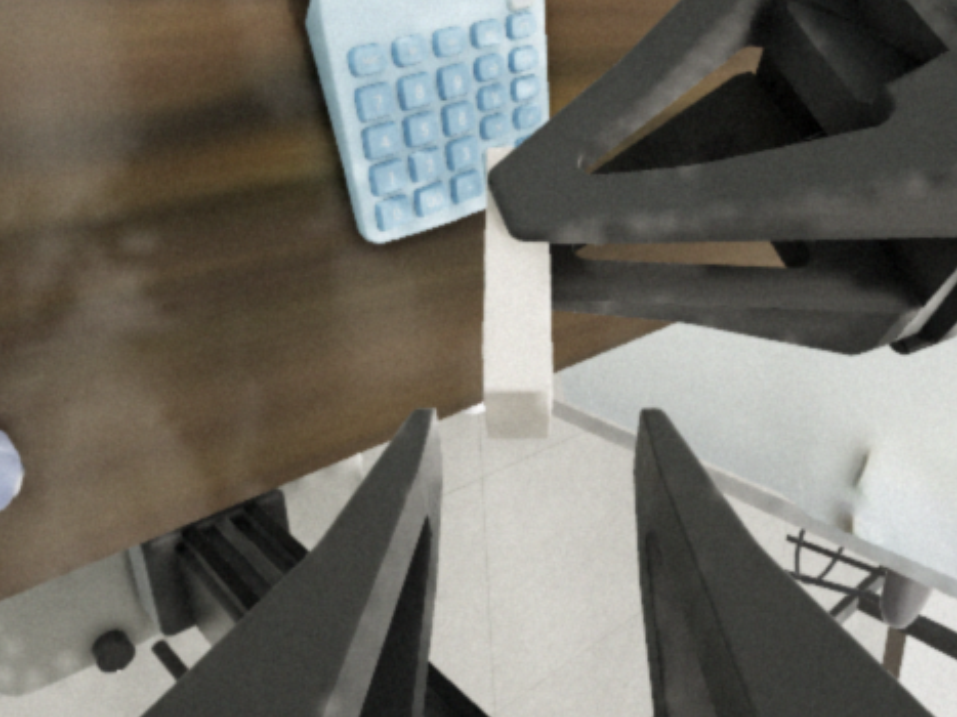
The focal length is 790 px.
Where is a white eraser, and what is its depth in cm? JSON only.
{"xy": [529, 293], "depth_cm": 12.6}
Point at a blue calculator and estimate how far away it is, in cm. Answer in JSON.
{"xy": [408, 72], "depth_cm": 35.9}
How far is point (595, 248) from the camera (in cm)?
49.7
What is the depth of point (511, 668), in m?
1.745
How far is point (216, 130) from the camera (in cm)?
32.5
